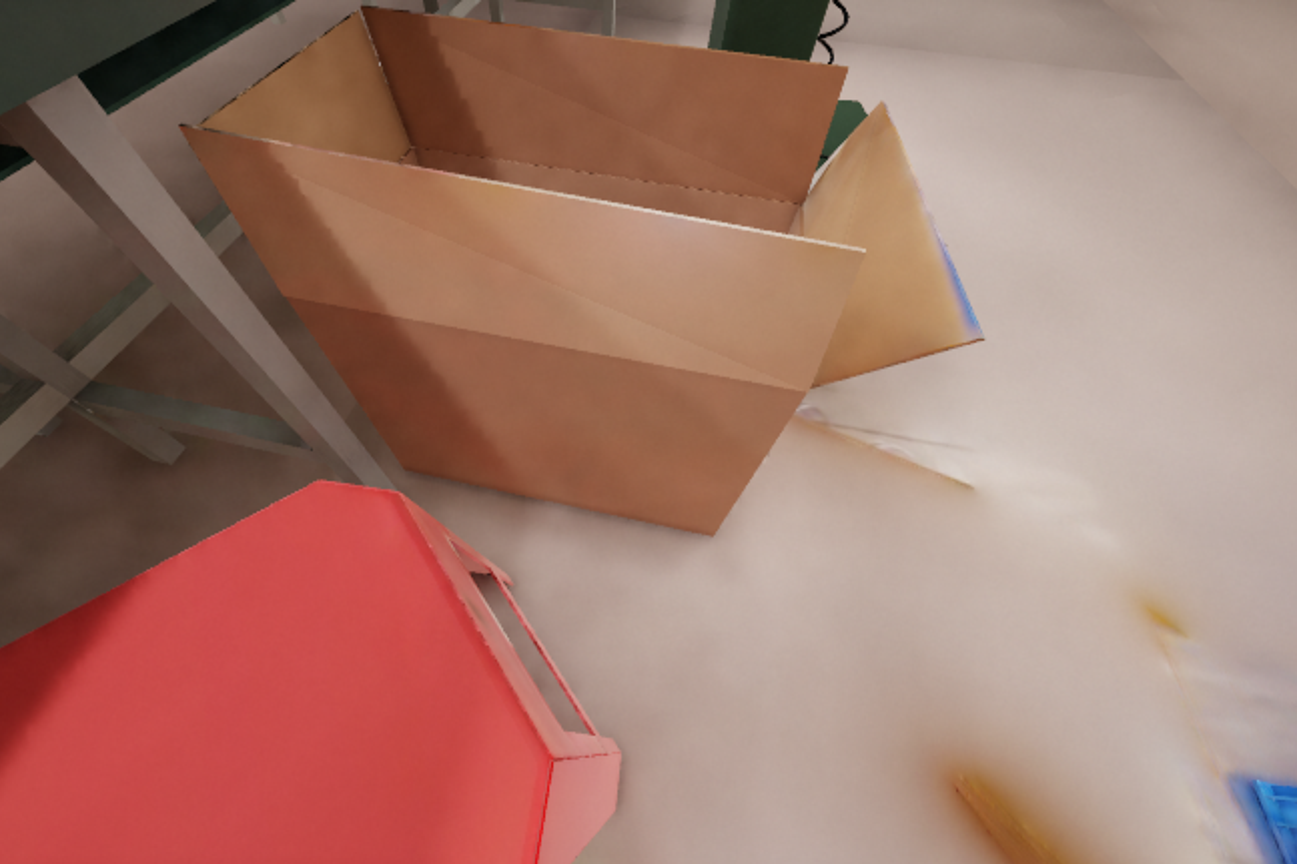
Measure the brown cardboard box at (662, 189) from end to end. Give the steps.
Actual span ≈ 72.0 cm
Edge pixels: (351, 392), (847, 70)
Span in pixels = √((847 − 351)² + (392 − 70)²) = 591 px
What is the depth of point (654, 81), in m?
0.56
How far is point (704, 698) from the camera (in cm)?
71.1
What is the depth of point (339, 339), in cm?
59.2
